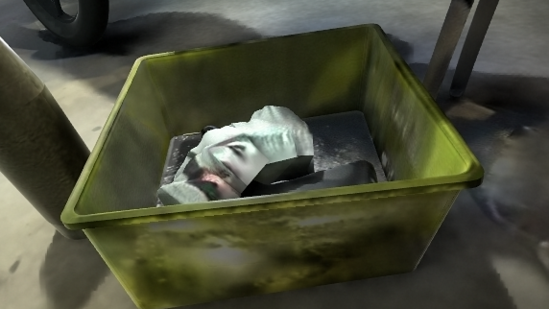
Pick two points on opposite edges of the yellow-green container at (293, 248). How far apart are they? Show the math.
Real size ≈ 36.8 cm
Edge pixels: (71, 194), (461, 137)
Apparent size = sqrt((461 - 71)^2 + (194 - 137)^2) = 394 px
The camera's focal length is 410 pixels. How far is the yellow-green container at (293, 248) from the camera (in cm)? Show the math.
Distance from the camera = focal length * real size / apparent size = 410 * 36.8 / 394 = 38.3 cm
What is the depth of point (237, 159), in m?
0.45
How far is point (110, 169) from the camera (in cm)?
46.7
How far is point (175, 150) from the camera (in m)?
0.68
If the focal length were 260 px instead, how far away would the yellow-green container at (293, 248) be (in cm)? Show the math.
Distance from the camera = focal length * real size / apparent size = 260 * 36.8 / 394 = 24.3 cm
